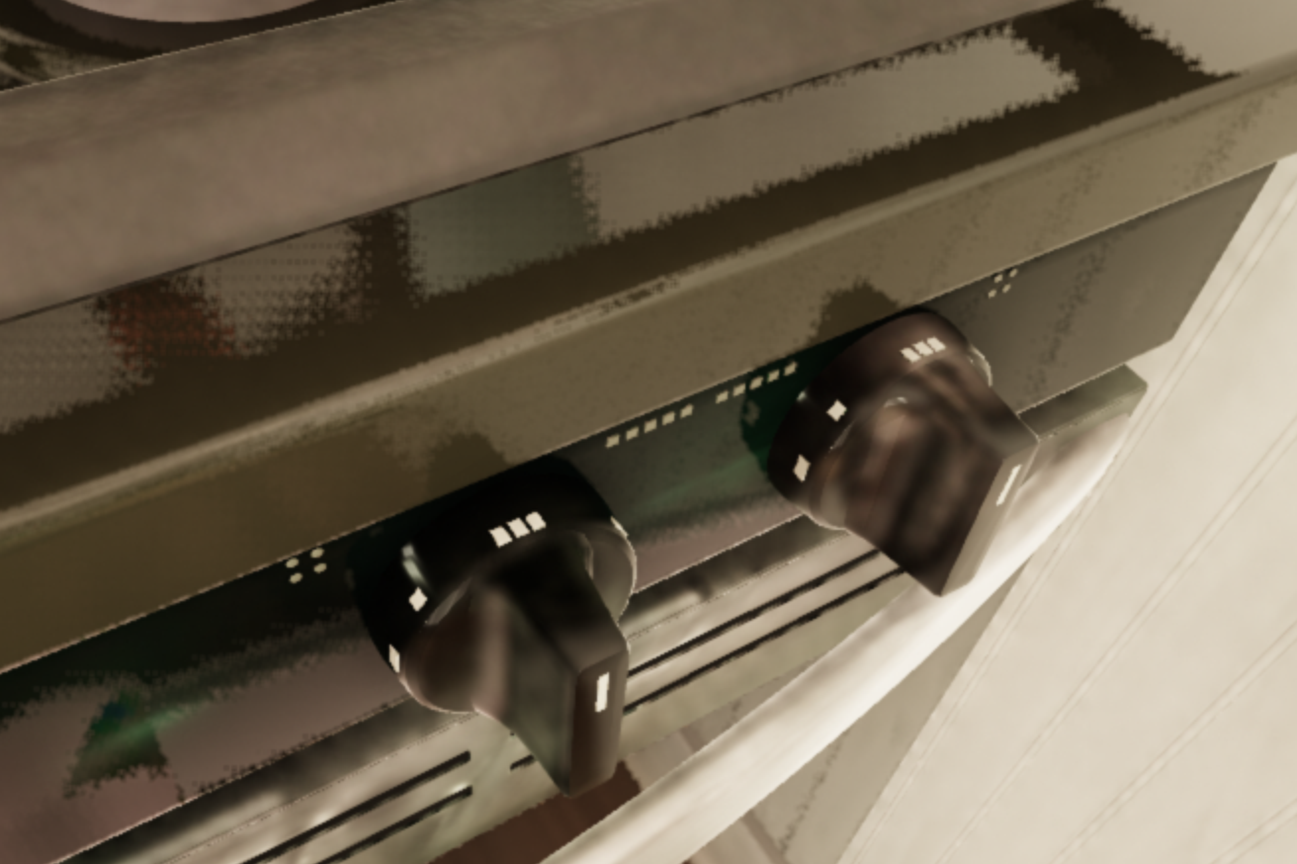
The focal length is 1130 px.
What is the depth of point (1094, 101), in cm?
21.4
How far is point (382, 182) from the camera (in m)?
0.14
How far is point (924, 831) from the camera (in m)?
0.69
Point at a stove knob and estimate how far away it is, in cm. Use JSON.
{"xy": [485, 607], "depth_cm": 19.7}
